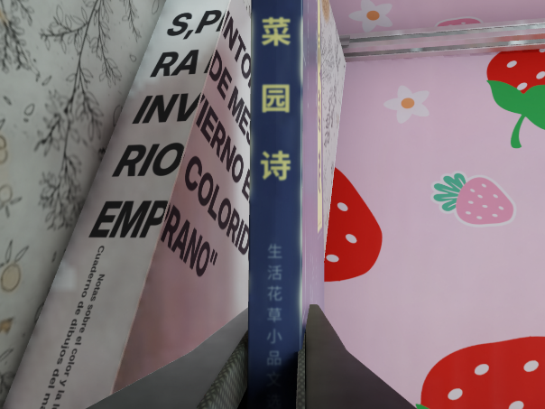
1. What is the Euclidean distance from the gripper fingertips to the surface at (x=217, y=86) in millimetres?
143 mm
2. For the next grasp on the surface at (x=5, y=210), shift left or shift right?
left
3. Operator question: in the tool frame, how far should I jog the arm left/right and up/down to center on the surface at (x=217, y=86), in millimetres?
left: 39 mm, up: 34 mm
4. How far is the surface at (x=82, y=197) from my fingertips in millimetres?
120 mm
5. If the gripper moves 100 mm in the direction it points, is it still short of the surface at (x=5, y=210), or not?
no
